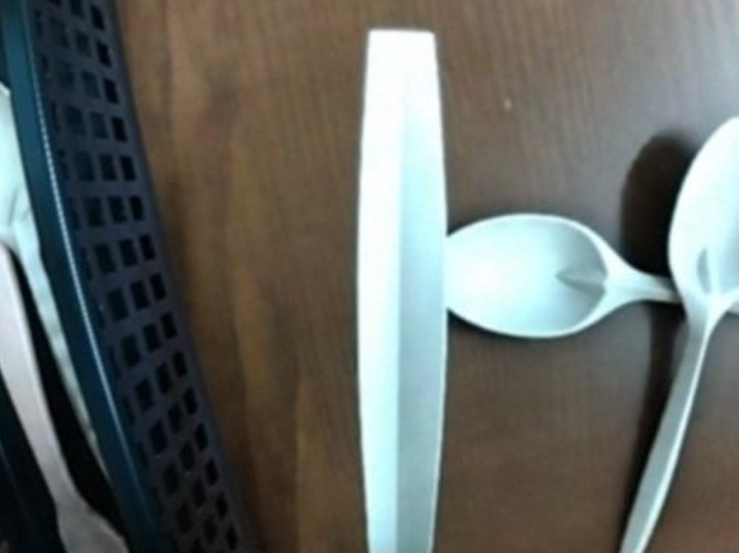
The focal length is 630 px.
Q: the depth at the spot at (46, 376)? Report lengths in centimeters. Digits only.
A: 21.3
Q: From where this photo was taken, how far away is the white spoon @ (555, 264)? Report lengths in centimeters. Digits only.
A: 19.4
Q: Is the spot at (584, 351) nearer the camera than the black plastic basket @ (161, 463), or is it the reverse?
A: black plastic basket @ (161, 463)
Q: What distance is the spot at (120, 538) from the camera at? Report lengths in centimeters. Digits only.
A: 21.0
Q: Which is the more distant of the spot at (200, 521) and the spot at (428, 103)?
A: spot at (200, 521)
Q: If I'm looking through this camera, how far away is the spot at (384, 5)? Report lengths in centimeters. Digits only.
A: 18.9
